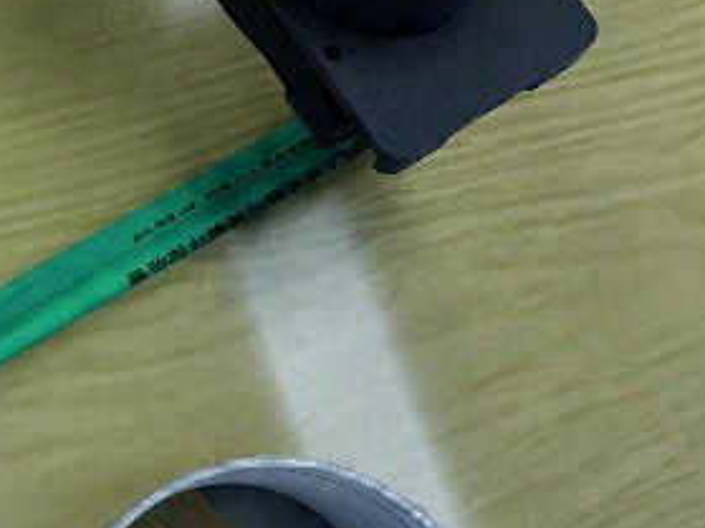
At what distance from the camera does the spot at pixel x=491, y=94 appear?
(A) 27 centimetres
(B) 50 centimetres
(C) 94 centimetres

A

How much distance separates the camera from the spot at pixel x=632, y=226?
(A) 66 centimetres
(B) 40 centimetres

B

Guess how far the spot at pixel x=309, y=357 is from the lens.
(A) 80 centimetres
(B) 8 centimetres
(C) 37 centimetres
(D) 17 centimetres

C

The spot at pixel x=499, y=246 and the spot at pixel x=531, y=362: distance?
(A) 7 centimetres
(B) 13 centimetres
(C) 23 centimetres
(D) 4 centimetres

D

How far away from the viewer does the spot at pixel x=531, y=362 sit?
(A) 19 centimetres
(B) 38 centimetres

B

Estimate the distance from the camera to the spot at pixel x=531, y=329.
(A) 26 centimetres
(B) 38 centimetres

B

